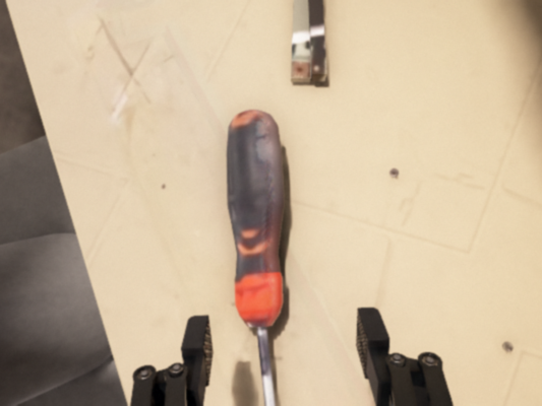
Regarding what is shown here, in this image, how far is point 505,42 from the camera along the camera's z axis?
0.831 feet

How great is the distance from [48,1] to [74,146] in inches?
3.61

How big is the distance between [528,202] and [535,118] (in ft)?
0.155

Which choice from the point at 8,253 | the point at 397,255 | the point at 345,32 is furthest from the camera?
the point at 8,253

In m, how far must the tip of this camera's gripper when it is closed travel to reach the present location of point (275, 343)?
0.055

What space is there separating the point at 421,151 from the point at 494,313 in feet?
0.293

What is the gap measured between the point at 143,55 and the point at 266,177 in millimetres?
109

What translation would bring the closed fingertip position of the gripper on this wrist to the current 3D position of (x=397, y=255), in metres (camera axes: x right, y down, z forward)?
(0.059, -0.024, 0.060)

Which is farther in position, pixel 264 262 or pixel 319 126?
pixel 319 126

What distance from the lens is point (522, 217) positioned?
0.234 m

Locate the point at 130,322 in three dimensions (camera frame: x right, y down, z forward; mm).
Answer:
(-71, 60, 226)

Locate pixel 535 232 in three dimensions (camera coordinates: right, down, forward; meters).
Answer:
(0.135, 0.015, 0.233)

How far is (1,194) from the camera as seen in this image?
0.593 m

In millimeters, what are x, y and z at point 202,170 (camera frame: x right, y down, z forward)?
(-37, -18, 241)

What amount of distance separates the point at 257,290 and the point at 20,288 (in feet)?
1.152

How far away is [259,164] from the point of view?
0.211 meters

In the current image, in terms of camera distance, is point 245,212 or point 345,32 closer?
point 245,212

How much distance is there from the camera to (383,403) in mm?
146

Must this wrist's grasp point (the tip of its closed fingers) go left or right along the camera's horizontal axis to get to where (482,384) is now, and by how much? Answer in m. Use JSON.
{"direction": "right", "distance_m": 0.097}

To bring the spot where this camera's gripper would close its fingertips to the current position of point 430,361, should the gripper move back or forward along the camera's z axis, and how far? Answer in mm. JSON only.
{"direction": "back", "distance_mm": 27}

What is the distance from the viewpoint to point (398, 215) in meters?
0.235

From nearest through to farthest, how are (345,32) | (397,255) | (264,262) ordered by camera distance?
1. (264,262)
2. (397,255)
3. (345,32)

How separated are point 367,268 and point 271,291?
0.055 m

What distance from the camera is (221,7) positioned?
0.850ft

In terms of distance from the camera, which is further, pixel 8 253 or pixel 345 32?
pixel 8 253

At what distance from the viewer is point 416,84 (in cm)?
24.9

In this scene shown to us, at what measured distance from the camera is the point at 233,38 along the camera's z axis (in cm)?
25.5
